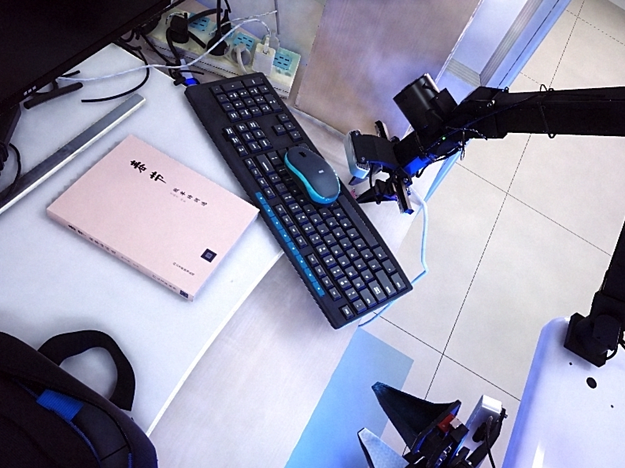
Quick check: the pink book @ (171, 245) wider than 40 cm?
No.
Estimate the distance that separates the black keyboard @ (326, 241) and the pink book @ (171, 245). Use centimeters. Leave out the unit.
21
what depth is the black keyboard @ (326, 241) at
Use centimeters. Leave out the unit.
80
The pink book @ (171, 245) is how far from the camera? Use centimeters. Leave out the unit.
72
